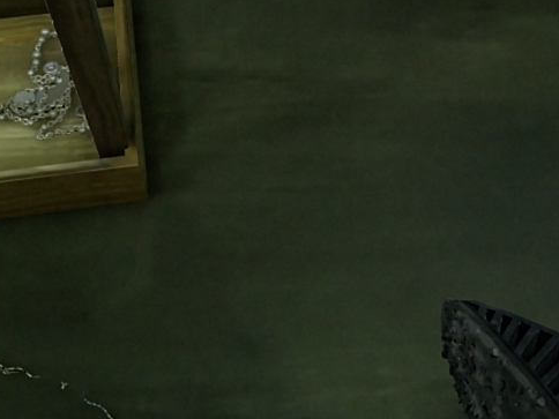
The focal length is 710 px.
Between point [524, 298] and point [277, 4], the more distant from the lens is point [277, 4].
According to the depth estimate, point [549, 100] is 442 millimeters from the camera.
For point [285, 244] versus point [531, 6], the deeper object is point [531, 6].
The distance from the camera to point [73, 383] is 352 millimeters.
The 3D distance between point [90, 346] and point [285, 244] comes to 117 millimeters.
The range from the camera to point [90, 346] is 361 millimeters.
